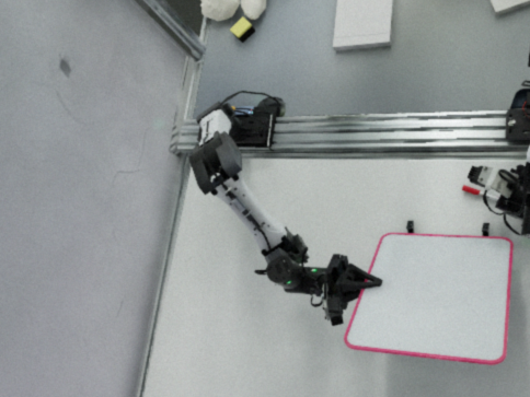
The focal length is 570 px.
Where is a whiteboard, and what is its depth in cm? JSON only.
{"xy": [437, 280], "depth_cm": 113.1}
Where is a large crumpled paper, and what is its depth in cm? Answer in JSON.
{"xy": [225, 6], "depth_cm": 162.6}
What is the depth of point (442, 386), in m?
1.222
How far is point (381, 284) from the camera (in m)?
1.143
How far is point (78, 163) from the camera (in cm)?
127.2
